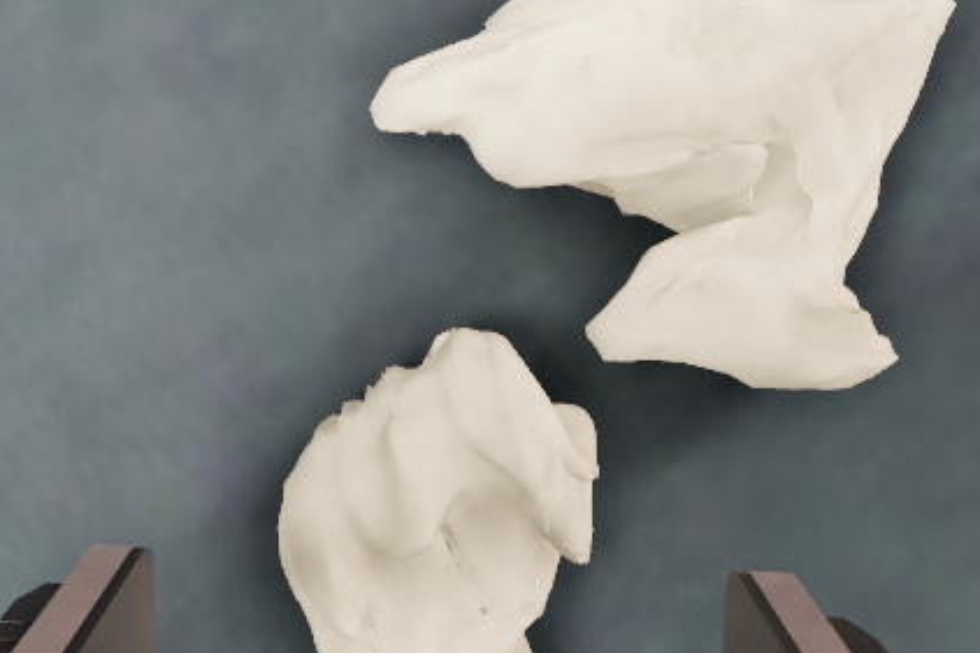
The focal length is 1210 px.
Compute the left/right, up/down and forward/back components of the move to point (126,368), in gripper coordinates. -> left by 4.9 cm / up by 2.1 cm / forward by 4.3 cm
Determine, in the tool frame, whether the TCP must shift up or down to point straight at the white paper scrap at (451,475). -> up
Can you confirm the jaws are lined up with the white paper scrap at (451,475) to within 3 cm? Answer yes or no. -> yes
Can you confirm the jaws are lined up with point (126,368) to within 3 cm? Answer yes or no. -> no
